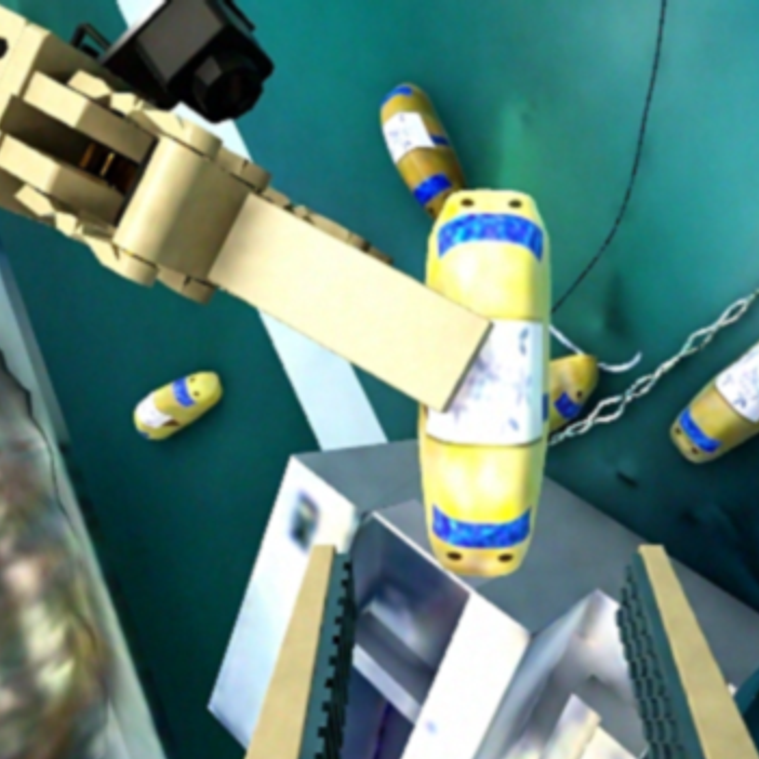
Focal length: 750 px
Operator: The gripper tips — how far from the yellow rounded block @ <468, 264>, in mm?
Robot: approximately 63 mm
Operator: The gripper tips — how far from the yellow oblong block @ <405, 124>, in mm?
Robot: approximately 329 mm
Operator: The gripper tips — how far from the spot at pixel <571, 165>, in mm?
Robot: approximately 301 mm
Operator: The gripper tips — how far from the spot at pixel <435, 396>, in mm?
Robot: approximately 37 mm
